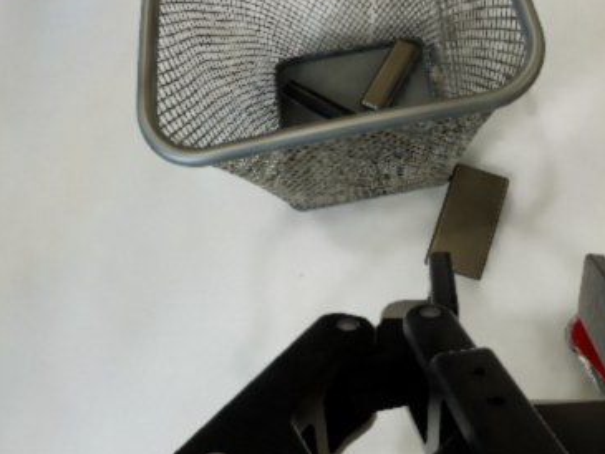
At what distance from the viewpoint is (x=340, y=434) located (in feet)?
0.369

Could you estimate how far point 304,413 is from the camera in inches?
3.67

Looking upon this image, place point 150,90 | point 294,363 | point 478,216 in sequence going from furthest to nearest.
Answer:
point 478,216
point 150,90
point 294,363

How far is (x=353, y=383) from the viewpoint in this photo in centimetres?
11.2

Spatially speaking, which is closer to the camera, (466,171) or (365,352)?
(365,352)

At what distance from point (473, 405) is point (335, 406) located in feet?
0.150

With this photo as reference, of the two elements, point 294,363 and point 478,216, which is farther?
point 478,216

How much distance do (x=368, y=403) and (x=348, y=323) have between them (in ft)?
0.063

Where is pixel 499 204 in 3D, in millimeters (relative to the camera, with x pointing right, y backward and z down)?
(79, -204, -9)

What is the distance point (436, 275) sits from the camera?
0.140 meters

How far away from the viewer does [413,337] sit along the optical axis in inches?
4.29

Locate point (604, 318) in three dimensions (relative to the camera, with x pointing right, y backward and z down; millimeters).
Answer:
(81, -127, 27)

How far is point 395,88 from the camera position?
0.716ft

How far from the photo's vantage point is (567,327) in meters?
0.190

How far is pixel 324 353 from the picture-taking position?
104mm

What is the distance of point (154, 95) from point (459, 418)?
10.2 centimetres

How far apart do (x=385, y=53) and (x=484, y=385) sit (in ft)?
0.595
